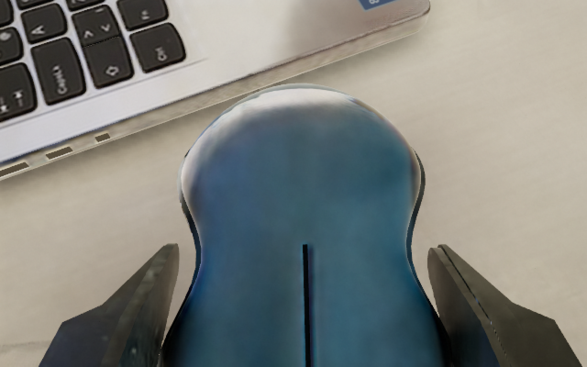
**Question:** What's the distance from my viewpoint to the surface at <175, 42>?
**Answer:** 21.3 cm

**Question:** Report the point-to-point distance between the surface at <292, 170> and the surface at <175, 42>.
**Answer:** 12.6 cm

**Question:** What's the range from the camera to the surface at <291, 310>?
**Answer:** 10.1 cm

**Question:** Quick one: depth of the surface at <271, 263>?
**Answer:** 10.2 cm

**Question:** Guess how far the surface at <545, 102> is from the lens.
**Answer:** 22.1 cm

**Question:** The surface at <292, 170> or the surface at <351, 85>, which one's closer?
**Answer:** the surface at <292, 170>

**Question:** How far is the surface at <112, 341> from where the picture was taken?
**Answer:** 8.8 cm

